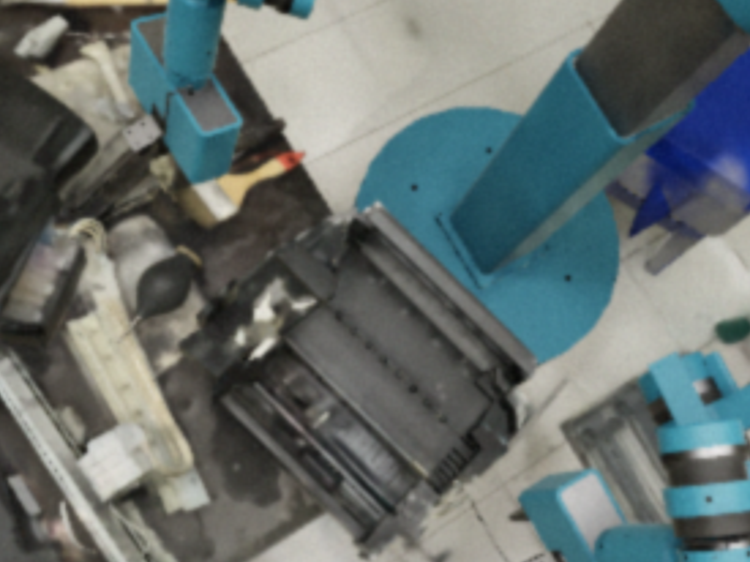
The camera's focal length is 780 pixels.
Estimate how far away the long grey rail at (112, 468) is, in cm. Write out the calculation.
Actual size ≈ 10.1 cm
Edges: (66, 499), (149, 445)
Size in the image = √((149 − 66)² + (499 − 445)²) = 99 px
Distance = focal length × actual size ÷ size in the image = 780 × 10.1 ÷ 99 = 79.6 cm
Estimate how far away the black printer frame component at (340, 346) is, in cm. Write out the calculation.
Actual size ≈ 37.4 cm
Edges: (259, 262), (472, 482)
Size in the image = √((472 − 259)² + (482 − 262)²) = 306 px
Distance = focal length × actual size ÷ size in the image = 780 × 37.4 ÷ 306 = 95.3 cm
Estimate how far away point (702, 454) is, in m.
0.512
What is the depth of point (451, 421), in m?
0.987
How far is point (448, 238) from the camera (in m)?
1.538
